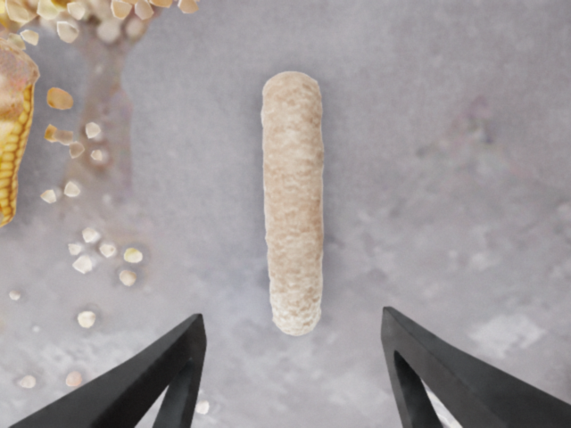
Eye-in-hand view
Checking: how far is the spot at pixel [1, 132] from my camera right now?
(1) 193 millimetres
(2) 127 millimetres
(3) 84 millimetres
2
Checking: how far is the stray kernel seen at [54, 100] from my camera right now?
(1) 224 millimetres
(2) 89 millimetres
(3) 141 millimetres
3
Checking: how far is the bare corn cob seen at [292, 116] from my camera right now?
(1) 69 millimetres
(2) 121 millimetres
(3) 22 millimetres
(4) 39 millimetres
2
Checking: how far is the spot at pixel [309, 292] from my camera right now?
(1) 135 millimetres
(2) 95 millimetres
1
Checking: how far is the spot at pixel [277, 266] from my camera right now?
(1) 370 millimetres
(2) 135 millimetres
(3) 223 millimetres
2
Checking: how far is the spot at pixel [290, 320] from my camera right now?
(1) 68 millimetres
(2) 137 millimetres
2
